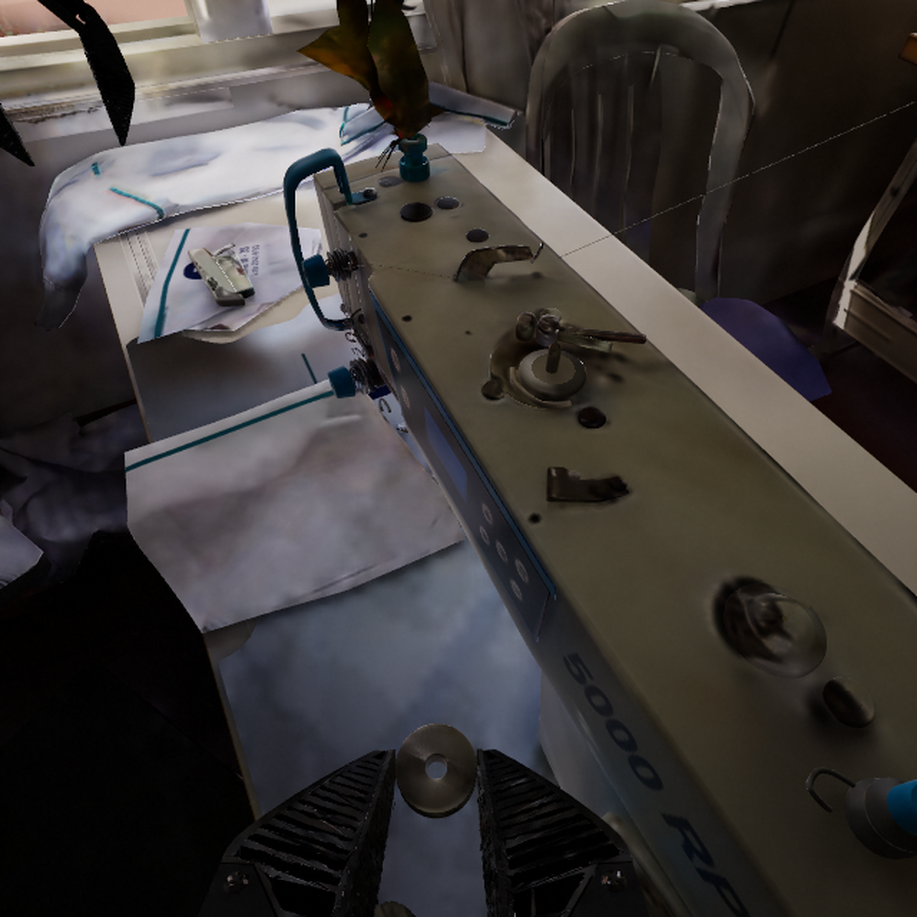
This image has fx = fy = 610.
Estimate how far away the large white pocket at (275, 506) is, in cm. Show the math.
Actual size ≈ 21.4 cm
Opposite edges: (144, 554), (415, 456)
Size in pixels = sqrt((415 - 144)^2 + (554 - 456)^2) = 288 px
Distance = focal length * actual size / size in pixels = 610 * 21.4 / 288 = 45.3 cm
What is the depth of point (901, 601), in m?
0.20
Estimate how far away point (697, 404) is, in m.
0.25
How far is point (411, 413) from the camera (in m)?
0.31
